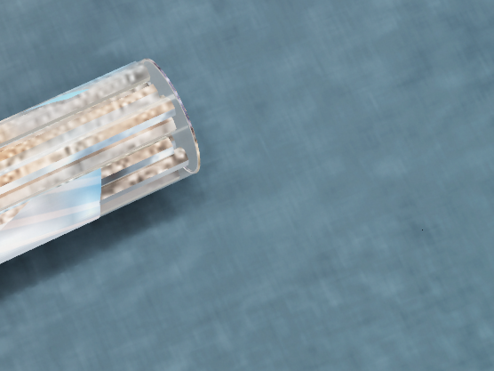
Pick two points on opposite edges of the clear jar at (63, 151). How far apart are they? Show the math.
Real size ≈ 4.7 cm
Endpoints: (42, 102), (94, 219)
Apparent size = √((94 - 42)² + (219 - 102)²) = 128 px
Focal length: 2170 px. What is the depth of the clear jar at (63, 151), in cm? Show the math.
Distance from the camera = focal length · real size / apparent size = 2170 · 4.7 / 128 = 79.7 cm
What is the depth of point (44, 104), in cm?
80.1
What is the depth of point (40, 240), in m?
0.792
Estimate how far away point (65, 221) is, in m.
0.790
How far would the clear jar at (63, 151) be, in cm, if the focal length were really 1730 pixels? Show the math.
Distance from the camera = focal length · real size / apparent size = 1730 · 4.7 / 128 = 63.5 cm
